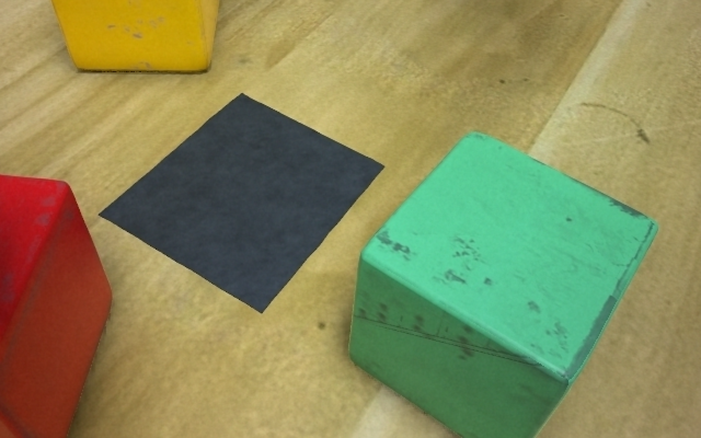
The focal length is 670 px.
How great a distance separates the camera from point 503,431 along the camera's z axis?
0.12 meters

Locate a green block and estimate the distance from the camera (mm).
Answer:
(489,309), 107 mm

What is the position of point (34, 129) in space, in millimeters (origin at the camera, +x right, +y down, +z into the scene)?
(-87, -25, 183)

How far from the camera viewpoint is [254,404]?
0.14 meters

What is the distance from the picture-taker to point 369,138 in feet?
0.62

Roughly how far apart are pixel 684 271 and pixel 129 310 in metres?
0.13

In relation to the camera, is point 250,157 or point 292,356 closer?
point 292,356

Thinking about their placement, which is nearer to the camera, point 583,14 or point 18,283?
point 18,283

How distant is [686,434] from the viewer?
0.14 metres

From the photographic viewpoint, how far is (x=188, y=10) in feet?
0.60

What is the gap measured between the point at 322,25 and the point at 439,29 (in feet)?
0.13

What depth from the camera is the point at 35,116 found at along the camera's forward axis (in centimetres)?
18.6

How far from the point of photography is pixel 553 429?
0.450 ft

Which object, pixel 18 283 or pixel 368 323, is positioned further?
pixel 368 323

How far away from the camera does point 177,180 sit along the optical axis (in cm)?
17.4

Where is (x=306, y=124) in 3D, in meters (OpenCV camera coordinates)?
(-0.013, -0.027, 0.190)

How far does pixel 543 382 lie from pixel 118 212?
11.1 cm

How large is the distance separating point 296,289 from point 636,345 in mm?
78
